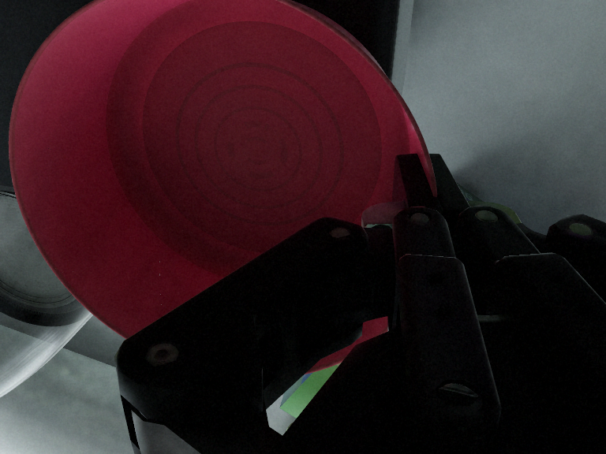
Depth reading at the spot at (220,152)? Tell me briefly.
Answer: Around 20.1 cm.
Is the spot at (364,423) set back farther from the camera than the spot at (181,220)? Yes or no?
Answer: no
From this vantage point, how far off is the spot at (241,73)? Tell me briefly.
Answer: The depth is 18.6 cm.
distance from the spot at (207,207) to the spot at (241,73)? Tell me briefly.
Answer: Around 5.3 cm.
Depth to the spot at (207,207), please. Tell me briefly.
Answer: Maybe 21.4 cm.
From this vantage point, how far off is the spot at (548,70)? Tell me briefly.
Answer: Roughly 36.1 cm from the viewpoint.
